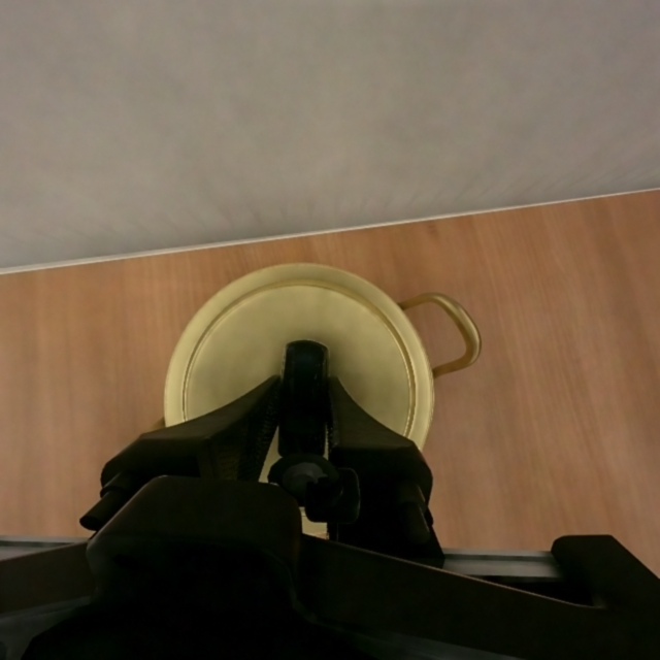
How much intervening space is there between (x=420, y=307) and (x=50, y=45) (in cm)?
25.3

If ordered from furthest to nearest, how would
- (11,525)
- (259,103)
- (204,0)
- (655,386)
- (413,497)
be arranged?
(655,386)
(11,525)
(259,103)
(204,0)
(413,497)

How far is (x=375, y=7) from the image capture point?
7.4 centimetres

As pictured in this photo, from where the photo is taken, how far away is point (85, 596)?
22mm

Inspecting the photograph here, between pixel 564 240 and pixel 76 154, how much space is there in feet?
1.377

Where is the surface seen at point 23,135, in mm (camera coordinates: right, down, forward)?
(-152, -96, 95)

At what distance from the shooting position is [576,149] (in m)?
0.154

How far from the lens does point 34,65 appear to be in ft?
0.246

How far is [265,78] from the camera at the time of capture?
0.289ft

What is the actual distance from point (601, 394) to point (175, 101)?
416 millimetres

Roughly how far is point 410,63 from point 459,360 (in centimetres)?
15.2

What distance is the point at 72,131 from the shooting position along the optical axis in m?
0.096

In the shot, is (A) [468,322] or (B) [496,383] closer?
(A) [468,322]

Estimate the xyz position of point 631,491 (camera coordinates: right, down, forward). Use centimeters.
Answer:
(30.6, 16.4, 19.4)

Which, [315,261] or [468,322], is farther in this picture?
[315,261]

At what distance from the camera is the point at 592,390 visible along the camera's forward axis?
202mm

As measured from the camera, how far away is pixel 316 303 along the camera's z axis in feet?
0.399
